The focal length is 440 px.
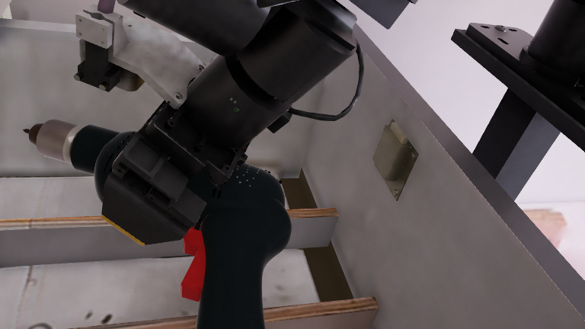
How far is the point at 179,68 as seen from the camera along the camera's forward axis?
296 millimetres

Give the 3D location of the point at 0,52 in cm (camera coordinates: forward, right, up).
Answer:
(37.0, -24.6, 9.4)

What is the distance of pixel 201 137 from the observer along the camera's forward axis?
0.943 ft

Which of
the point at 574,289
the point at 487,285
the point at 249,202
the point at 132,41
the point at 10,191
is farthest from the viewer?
the point at 10,191

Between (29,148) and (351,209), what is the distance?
12.59 inches

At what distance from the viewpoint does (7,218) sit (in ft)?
1.332

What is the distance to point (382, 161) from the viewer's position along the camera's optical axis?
12.80 inches

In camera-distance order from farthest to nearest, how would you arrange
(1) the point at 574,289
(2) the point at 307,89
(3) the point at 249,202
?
(3) the point at 249,202, (2) the point at 307,89, (1) the point at 574,289

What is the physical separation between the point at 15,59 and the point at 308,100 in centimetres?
27.5

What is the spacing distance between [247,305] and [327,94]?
24.8 cm

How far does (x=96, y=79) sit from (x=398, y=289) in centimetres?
25.5

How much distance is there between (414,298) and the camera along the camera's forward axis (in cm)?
30.5

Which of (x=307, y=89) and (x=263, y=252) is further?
(x=263, y=252)

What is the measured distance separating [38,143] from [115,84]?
0.141 metres

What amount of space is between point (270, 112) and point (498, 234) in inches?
5.78

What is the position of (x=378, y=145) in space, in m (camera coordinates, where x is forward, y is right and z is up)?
(0.331, 0.065, 0.014)

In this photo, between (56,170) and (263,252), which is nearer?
(263,252)

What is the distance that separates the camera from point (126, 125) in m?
0.442

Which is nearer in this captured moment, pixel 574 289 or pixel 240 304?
pixel 574 289

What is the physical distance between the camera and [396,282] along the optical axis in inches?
12.91

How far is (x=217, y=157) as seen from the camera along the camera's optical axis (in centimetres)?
29.1

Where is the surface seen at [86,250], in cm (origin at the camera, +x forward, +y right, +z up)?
(37.7, -17.7, -7.4)

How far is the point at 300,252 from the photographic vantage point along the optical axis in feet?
1.448
